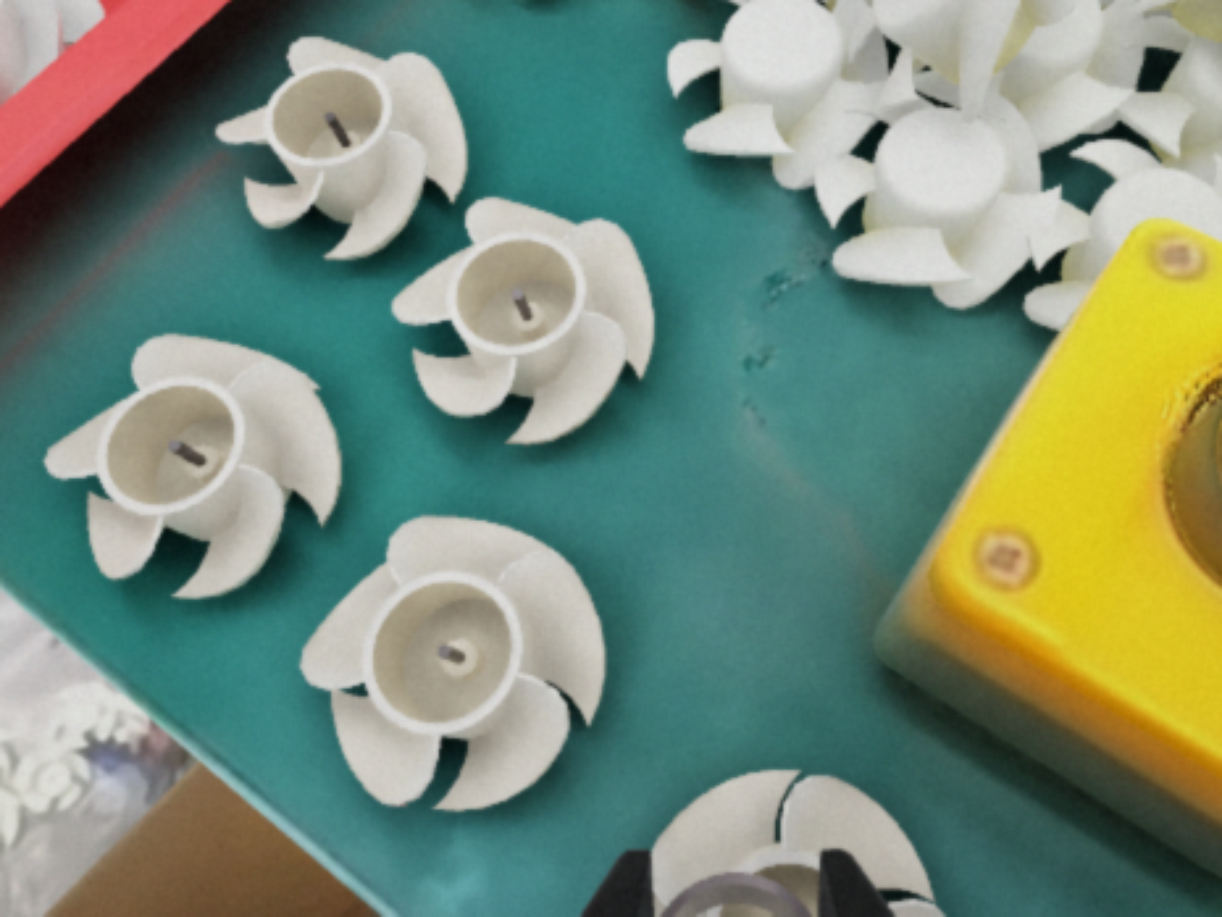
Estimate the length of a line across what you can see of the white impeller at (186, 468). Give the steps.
Physical size ≈ 4.8 cm
Endpoints: (89, 539), (309, 379)
Size in the image = √((309 − 89)² + (539 − 379)²) = 272 px
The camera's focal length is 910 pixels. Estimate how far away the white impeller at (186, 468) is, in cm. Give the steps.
Depth = focal length × physical size ÷ size in the image = 910 × 4.8 ÷ 272 = 16.1 cm
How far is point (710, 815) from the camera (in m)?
0.14
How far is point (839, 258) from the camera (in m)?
0.18
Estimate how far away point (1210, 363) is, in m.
0.12
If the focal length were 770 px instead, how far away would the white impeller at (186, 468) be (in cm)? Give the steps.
Depth = focal length × physical size ÷ size in the image = 770 × 4.8 ÷ 272 = 13.6 cm
